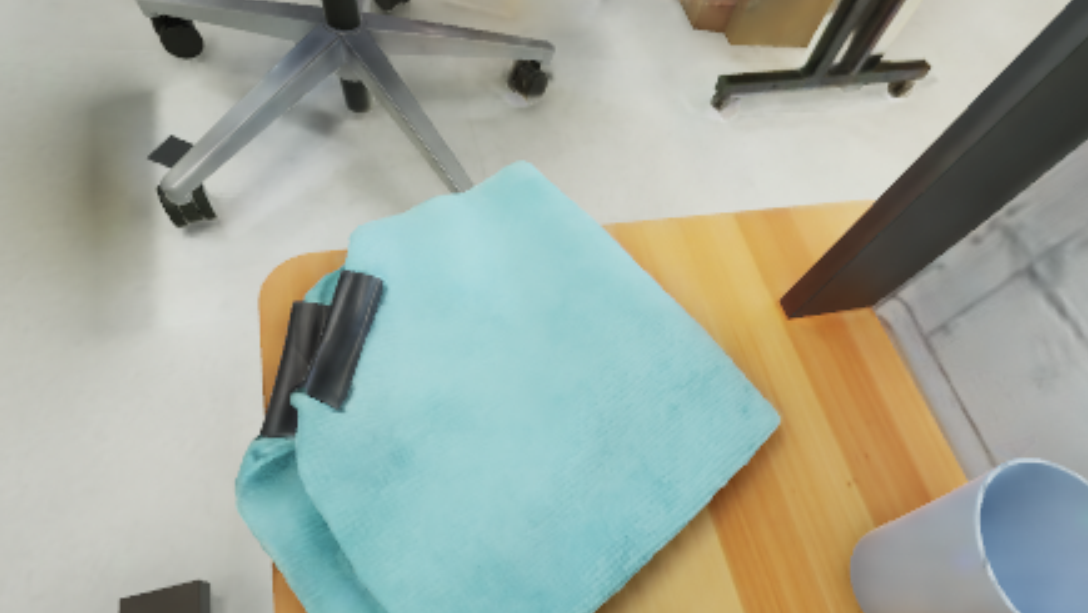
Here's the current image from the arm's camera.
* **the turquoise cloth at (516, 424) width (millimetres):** 156
